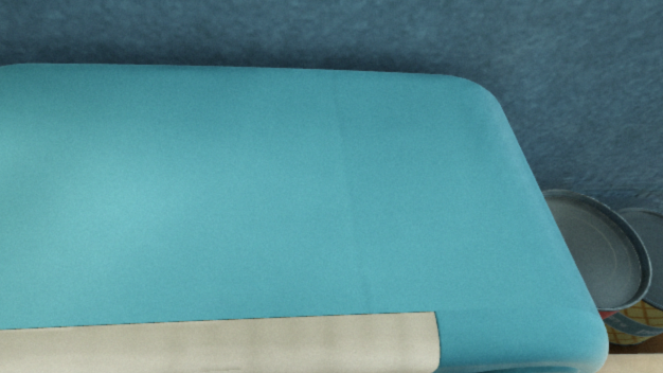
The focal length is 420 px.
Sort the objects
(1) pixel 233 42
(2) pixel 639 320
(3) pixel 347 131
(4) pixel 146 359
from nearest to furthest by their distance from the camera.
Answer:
(4) pixel 146 359
(3) pixel 347 131
(1) pixel 233 42
(2) pixel 639 320

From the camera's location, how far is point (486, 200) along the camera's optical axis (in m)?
0.12

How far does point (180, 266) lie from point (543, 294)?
9.2 cm

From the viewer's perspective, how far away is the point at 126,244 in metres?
0.10

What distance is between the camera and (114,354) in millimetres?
88

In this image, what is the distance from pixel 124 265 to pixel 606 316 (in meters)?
0.20

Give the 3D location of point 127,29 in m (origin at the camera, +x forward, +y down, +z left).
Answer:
(0.149, -0.056, 0.073)

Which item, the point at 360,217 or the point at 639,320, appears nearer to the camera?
the point at 360,217

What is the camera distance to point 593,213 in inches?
8.52

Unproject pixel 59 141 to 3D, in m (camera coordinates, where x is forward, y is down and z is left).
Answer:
(0.119, -0.013, 0.078)

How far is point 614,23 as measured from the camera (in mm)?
162

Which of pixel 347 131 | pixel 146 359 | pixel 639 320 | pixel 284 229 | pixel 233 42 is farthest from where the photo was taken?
pixel 639 320

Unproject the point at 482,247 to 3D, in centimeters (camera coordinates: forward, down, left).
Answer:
(11.5, 1.6, -4.1)

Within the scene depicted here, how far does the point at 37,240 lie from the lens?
0.10m

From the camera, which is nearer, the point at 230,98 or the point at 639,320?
the point at 230,98

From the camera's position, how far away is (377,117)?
14.0cm

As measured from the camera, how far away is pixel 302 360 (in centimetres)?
9.4

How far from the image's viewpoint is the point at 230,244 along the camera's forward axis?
10.6cm

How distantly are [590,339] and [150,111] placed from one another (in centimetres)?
13.9

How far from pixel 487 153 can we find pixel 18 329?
13.4 centimetres

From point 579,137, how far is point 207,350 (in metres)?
0.20

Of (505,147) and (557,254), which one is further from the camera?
(505,147)

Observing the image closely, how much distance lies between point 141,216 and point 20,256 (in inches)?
1.10
